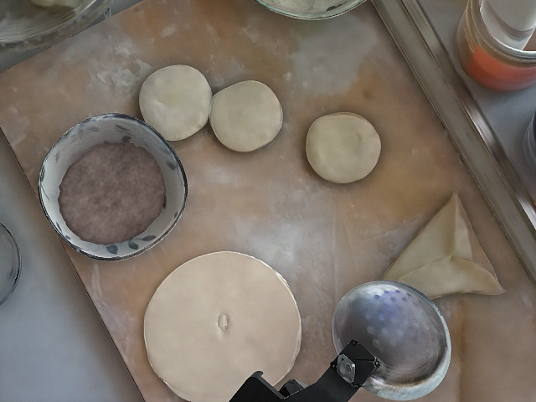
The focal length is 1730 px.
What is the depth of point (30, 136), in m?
1.40
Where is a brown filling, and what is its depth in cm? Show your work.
Position in the image: (110, 201)
Edge pixels: (63, 219), (159, 167)
Span in pixels = √((159 - 63)² + (219 - 167)²) = 109 px
Real span ≈ 8.7 cm
Depth = focal length · real span / span in pixels = 1730 · 8.7 / 109 = 138.1 cm
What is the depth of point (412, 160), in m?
1.41
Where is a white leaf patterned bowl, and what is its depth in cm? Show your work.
Position in the image: (48, 186)
Edge pixels: (65, 132), (159, 242)
Span in pixels = √((159 - 65)² + (242 - 132)²) = 145 px
Real span ≈ 11.3 cm
Depth = focal length · real span / span in pixels = 1730 · 11.3 / 145 = 134.8 cm
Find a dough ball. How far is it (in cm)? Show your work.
Position in the image: (332, 147)
Edge pixels: (305, 147), (381, 147)
Span in pixels = 381 - 305 = 76 px
Real span ≈ 6.1 cm
Depth = focal length · real span / span in pixels = 1730 · 6.1 / 76 = 138.9 cm
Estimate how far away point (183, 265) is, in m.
1.38
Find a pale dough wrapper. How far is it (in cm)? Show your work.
Position in the image: (240, 323)
Edge pixels: (147, 352), (294, 300)
Span in pixels = √((294 - 147)² + (352 - 300)²) = 156 px
Real span ≈ 12.4 cm
Depth = focal length · real span / span in pixels = 1730 · 12.4 / 156 = 137.5 cm
